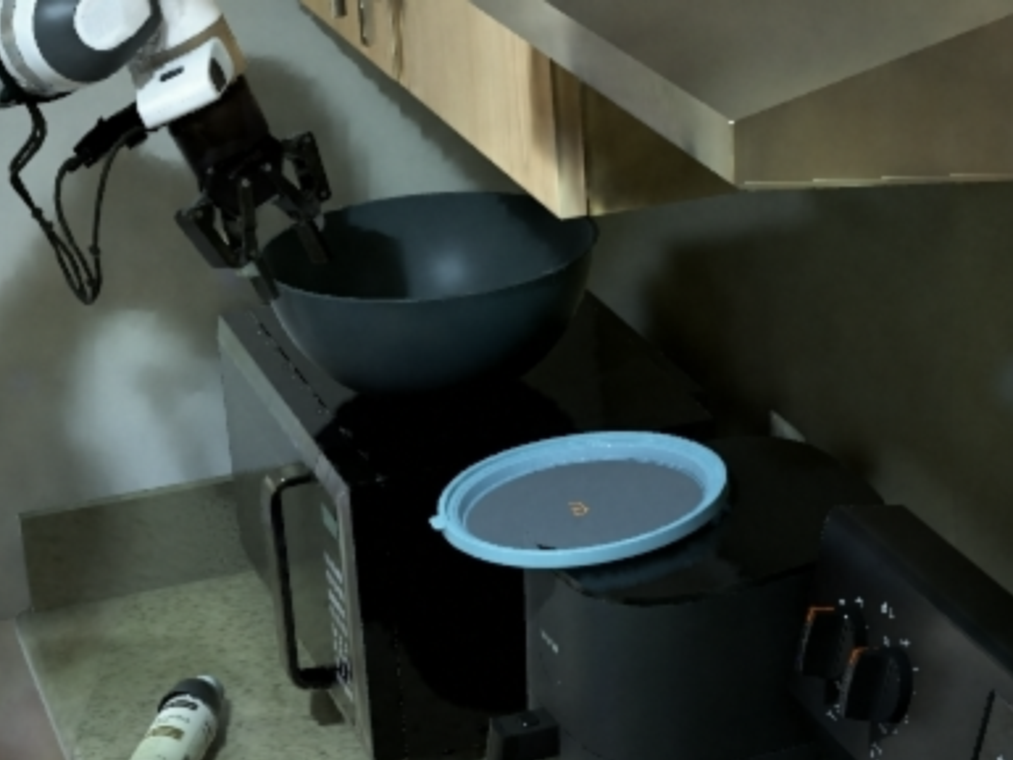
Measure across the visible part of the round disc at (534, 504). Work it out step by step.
Actual span ≈ 22.9 cm
Endpoints: (429, 518), (728, 481)
Apparent span = sqrt((728 - 429)^2 + (518 - 481)^2) = 301 px
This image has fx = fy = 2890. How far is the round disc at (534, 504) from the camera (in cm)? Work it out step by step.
Distance from the camera = focal length * actual span / apparent span = 2890 * 22.9 / 301 = 219.9 cm
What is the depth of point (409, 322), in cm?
235.7
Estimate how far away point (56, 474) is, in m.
2.79
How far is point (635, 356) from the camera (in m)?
2.56
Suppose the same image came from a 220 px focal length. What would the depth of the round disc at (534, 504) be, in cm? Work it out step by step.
Distance from the camera = focal length * actual span / apparent span = 220 * 22.9 / 301 = 16.7 cm
